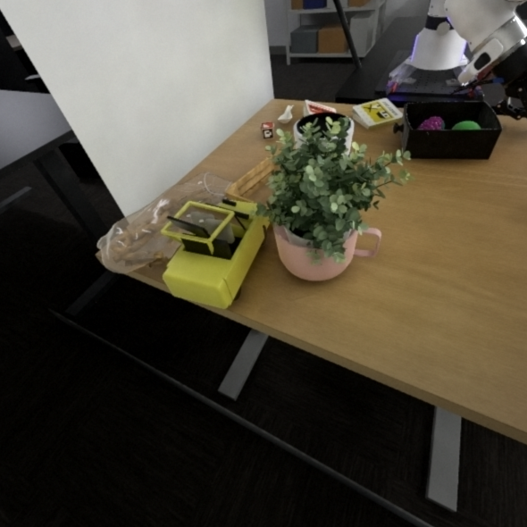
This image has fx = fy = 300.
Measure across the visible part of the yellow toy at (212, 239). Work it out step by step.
Actual size ≈ 16.8 cm
Edges: (196, 301), (223, 198)
Size in the image = sqrt((223 - 196)^2 + (301 - 198)^2) = 106 px
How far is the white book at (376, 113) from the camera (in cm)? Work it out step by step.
Actual size ≈ 10.9 cm
Edges: (354, 119), (396, 108)
Size in the image = sqrt((396 - 354)^2 + (119 - 108)^2) = 43 px
Distance = focal length * actual size / size in the image = 300 * 10.9 / 43 = 76.0 cm
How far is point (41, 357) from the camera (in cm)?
129.2
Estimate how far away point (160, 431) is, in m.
1.038
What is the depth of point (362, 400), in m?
1.033
